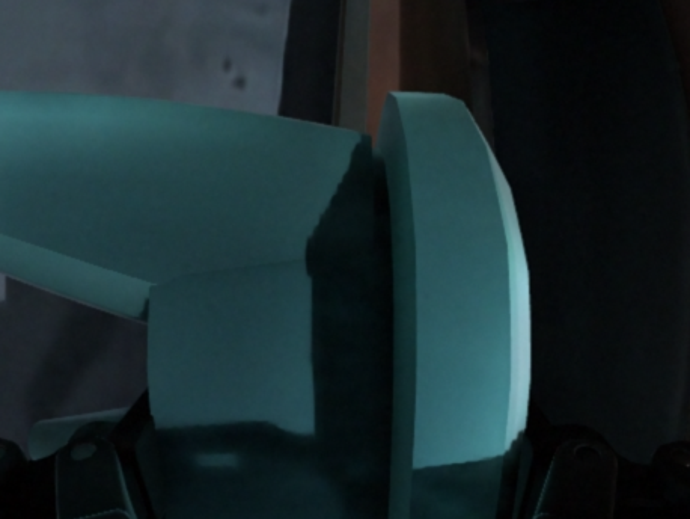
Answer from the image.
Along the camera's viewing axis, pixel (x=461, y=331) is 6.8 cm out.
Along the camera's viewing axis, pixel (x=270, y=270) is 8.5 cm out.
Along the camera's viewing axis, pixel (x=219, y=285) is 8.3 cm out.
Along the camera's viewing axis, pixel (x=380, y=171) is 10.5 cm out.
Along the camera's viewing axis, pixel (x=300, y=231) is 8.7 cm out.
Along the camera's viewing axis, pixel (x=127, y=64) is 34.7 cm out.
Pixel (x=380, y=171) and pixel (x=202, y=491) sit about 8.4 cm from each other.
